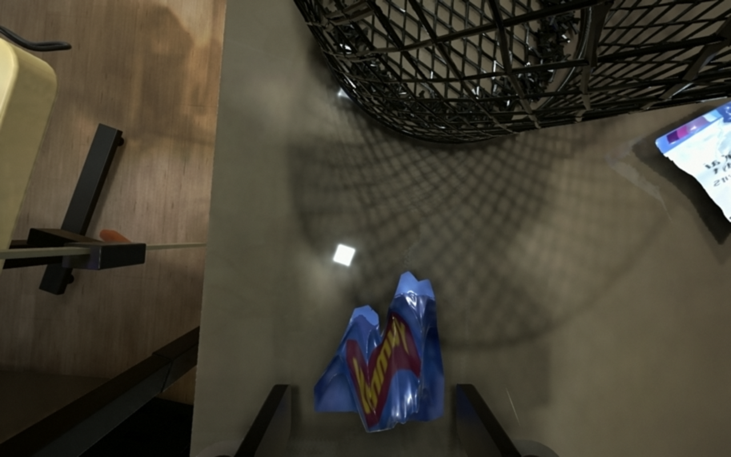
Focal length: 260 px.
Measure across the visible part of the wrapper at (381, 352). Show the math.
Physical size ≈ 4.7 cm
Edges: (332, 358), (439, 346)
Apparent size = √((439 - 332)² + (358 - 346)²) = 108 px
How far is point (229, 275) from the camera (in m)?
0.12
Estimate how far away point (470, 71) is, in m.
0.12
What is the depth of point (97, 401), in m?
0.42
